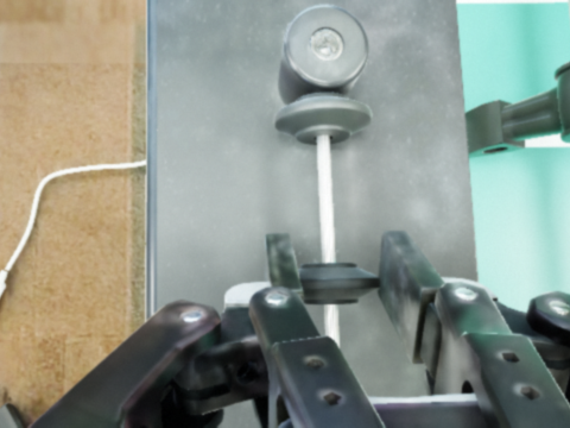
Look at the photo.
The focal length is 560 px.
[request] distance from camera to the surface at (128, 264)? Give it in metres. Just the number.
[reply] 1.025
[request] distance from camera to the score bead at (317, 281)? Give it in metres. Just the number.
[reply] 0.163
[request] distance from camera to the surface at (462, 382)? Give it in metres. Just the number.
[reply] 0.106
